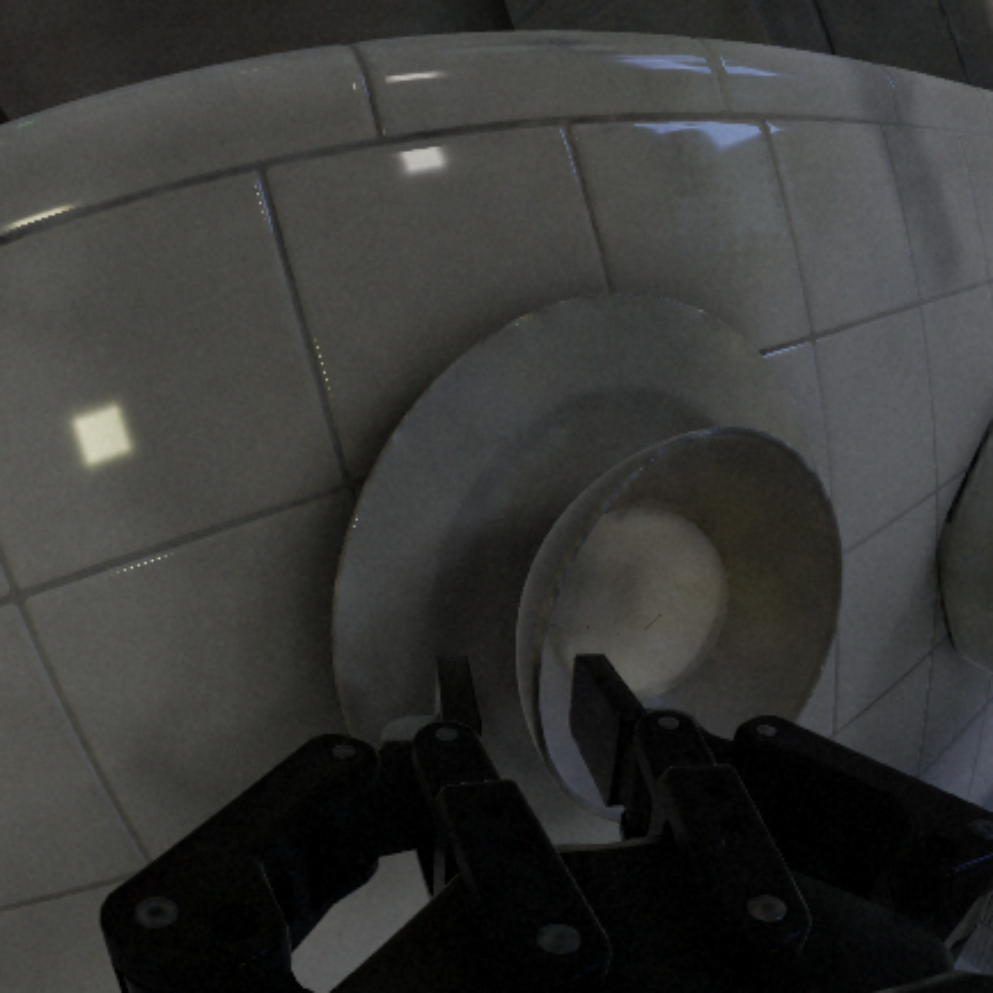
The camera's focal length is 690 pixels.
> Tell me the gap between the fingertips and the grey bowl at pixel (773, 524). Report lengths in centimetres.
12.0 cm
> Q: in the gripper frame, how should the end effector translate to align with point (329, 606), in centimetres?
left: 5.1 cm and up: 0.4 cm
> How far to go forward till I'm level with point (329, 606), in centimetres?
5.8 cm
